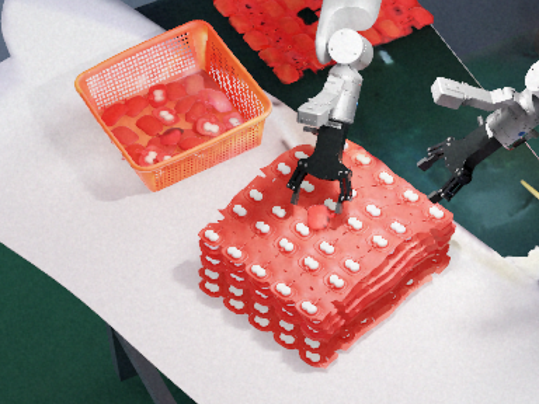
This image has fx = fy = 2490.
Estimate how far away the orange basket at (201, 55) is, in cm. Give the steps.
Real size ≈ 27.7 cm
Opposite edges: (110, 138), (246, 70)
Apparent size = sqrt((246 - 110)^2 + (138 - 70)^2) = 152 px
Distance from the camera = focal length * real size / apparent size = 2490 * 27.7 / 152 = 453.8 cm
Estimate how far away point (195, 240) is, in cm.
425.7
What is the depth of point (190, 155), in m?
4.28
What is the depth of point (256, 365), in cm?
405.1
